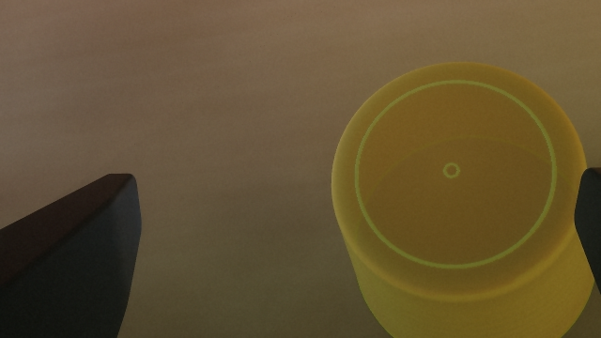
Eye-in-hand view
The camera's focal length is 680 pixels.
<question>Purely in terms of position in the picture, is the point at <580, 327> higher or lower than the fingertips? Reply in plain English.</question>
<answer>In the picture, the point at <580, 327> appears lower than the fingertips.</answer>
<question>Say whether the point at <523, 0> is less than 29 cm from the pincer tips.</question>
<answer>yes</answer>
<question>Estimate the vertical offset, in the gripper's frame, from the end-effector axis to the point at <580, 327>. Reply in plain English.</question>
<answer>Relative to where the jaws point in the wrist view, the point at <580, 327> is 8.0 cm down.</answer>
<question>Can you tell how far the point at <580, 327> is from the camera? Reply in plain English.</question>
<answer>Measured from the camera, the point at <580, 327> is 20.6 cm away.</answer>
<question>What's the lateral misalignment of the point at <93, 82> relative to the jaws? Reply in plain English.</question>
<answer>With respect to the gripper tips, the lateral displacement of the point at <93, 82> is 9.3 cm left.</answer>
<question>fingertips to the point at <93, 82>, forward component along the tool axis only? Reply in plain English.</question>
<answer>Counting only the direction the gripper points, the point at <93, 82> is ahead of the jaw tips by 17.4 cm.</answer>
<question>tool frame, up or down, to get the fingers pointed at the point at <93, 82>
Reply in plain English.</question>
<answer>In the gripper's own frame, the vertical direction toward the point at <93, 82> is down.</answer>
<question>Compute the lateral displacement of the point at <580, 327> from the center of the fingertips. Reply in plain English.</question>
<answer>Seen from the wrist camera, the point at <580, 327> is offset from the fingertips by 7.6 cm right.</answer>
